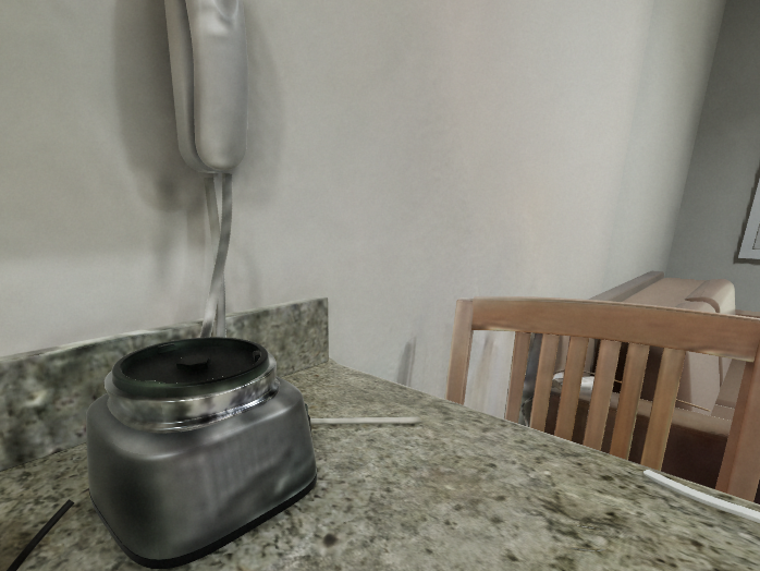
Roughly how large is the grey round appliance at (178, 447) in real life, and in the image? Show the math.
True span ≈ 17.9 cm
Endpoints: (90, 498), (291, 384)
Span in pixels = √((291 - 90)² + (498 - 384)²) = 231 px
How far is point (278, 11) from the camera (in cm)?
52.3
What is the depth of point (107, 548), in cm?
30.9
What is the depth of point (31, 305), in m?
0.408
